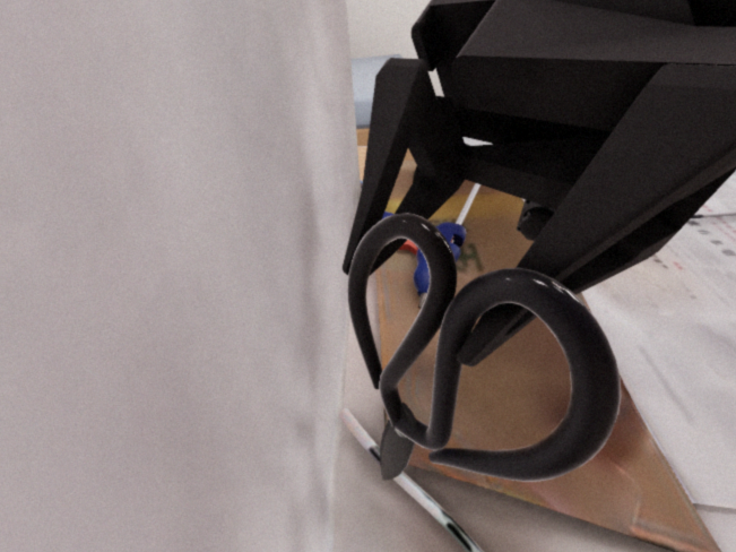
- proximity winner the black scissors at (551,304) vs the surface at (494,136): black scissors at (551,304)
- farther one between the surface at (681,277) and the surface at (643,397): surface at (681,277)
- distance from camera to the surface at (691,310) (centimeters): 26.0
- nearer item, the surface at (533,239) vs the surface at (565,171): surface at (565,171)
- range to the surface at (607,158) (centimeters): 6.3
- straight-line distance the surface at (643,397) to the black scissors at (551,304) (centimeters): 23.9
